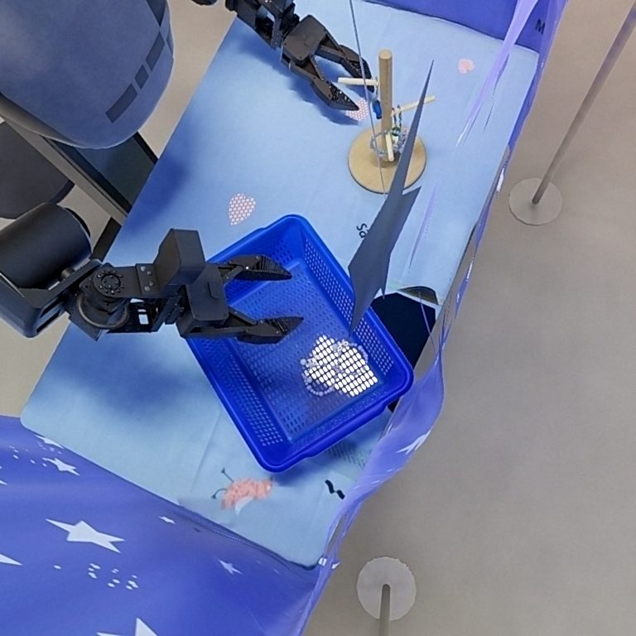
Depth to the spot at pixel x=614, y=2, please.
1.89 m.
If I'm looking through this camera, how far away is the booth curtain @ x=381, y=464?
0.50 m.
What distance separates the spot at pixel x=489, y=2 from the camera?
1.00 m.
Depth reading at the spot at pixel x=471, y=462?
1.57 m.
